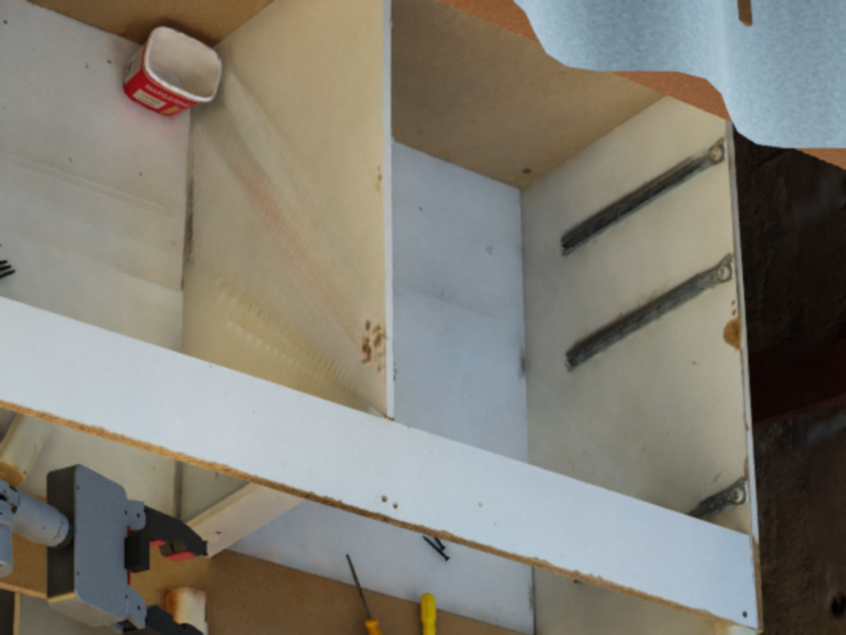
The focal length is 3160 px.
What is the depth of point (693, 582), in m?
4.301
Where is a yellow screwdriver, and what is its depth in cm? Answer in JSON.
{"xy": [426, 614], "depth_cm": 458.4}
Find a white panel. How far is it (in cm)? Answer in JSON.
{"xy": [242, 435], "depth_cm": 390.5}
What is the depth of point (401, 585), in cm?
463.0
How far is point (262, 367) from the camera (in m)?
4.347
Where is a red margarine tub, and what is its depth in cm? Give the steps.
Pixel: (191, 69)
Edges: (135, 55), (216, 96)
Size in pixels = sqrt((216 - 135)**2 + (96 - 55)**2) = 91 px
Actual size ~ 13.4 cm
Depth = focal length * actual size / size in pixels = 3160 * 13.4 / 91 = 465.3 cm
